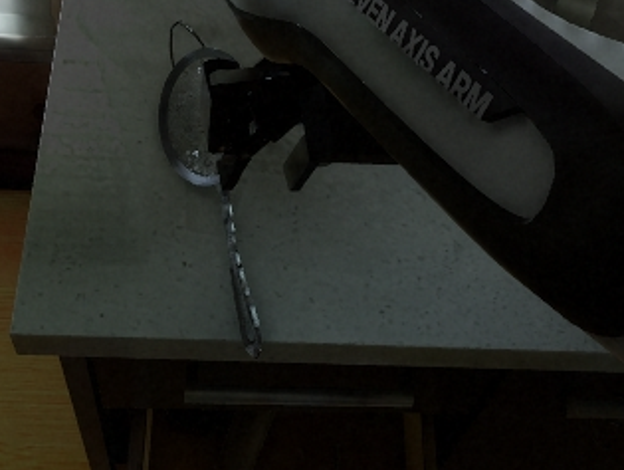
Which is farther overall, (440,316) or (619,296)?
(440,316)

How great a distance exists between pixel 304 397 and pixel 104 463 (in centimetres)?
32.2

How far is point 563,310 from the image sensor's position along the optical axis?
0.876 feet

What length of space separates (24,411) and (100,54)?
36.59 inches

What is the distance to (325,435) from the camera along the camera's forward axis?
1022mm

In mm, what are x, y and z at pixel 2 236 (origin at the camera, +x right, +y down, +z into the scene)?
(-510, 3, 1762)

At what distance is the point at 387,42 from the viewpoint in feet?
1.031

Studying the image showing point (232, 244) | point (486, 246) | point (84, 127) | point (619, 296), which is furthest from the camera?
point (84, 127)

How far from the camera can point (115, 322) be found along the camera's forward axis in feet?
2.391

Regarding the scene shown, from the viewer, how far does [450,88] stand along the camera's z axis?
0.287m

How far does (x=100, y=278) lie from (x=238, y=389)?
5.28 inches

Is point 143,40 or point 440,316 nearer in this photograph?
point 440,316

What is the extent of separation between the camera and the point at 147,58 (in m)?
0.838

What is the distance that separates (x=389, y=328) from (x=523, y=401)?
0.196 meters

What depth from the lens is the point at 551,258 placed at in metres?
0.261

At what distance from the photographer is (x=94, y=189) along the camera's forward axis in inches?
30.57

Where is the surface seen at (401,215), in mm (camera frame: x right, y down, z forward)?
(67, -15, 791)
